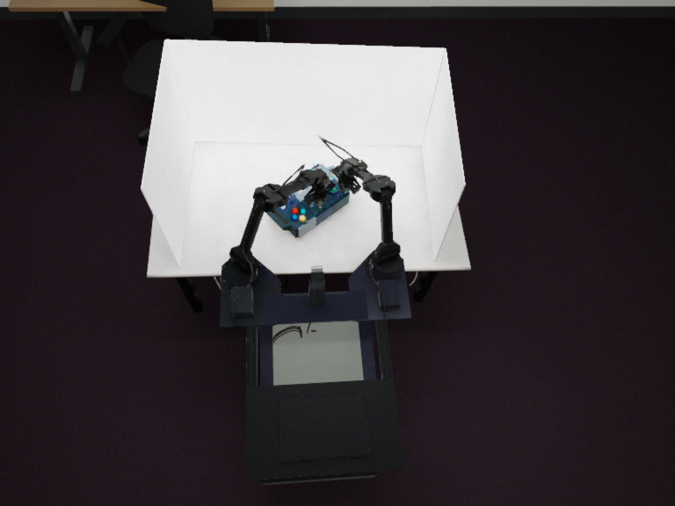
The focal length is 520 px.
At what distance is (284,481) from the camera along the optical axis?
2.395 metres

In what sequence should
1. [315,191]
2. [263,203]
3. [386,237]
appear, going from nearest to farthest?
[263,203]
[386,237]
[315,191]

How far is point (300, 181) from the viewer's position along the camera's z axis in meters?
2.034

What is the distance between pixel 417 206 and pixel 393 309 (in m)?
0.599

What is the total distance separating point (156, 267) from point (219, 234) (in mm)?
307

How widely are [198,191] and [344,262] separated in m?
0.773

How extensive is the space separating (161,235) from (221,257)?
0.973 feet

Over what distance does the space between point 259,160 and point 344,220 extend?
1.720 ft

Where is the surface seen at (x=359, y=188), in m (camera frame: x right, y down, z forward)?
(0.094, -0.282, 2.290)

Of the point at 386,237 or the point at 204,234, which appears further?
the point at 204,234

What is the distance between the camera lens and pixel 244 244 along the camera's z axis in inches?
78.59

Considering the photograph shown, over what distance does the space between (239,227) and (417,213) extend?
827 millimetres

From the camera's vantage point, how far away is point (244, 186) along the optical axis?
8.152ft

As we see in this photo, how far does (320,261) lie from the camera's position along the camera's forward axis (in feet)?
7.626

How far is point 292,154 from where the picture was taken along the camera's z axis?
101.87 inches

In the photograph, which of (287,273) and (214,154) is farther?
(214,154)

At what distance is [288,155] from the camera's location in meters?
2.584

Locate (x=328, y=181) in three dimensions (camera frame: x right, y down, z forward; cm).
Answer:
(-3.8, -29.7, 217.6)

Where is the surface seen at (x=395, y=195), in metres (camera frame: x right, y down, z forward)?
(0.275, -0.275, 2.507)

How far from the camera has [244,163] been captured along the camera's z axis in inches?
100.21

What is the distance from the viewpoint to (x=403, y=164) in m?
2.594

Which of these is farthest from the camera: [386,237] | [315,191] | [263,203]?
[315,191]

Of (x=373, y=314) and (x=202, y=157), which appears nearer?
(x=373, y=314)
